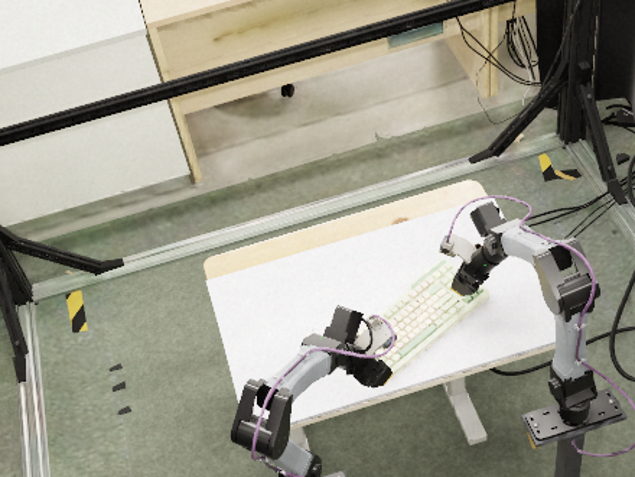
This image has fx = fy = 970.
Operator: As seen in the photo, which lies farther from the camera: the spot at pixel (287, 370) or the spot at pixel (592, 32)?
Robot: spot at pixel (592, 32)
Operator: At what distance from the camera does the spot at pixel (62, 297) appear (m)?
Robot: 3.45
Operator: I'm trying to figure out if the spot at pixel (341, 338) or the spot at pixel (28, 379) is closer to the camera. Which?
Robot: spot at pixel (341, 338)
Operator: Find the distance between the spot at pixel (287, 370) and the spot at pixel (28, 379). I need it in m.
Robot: 1.68
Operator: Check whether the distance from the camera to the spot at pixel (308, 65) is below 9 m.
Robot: yes
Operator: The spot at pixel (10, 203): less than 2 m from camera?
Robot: no
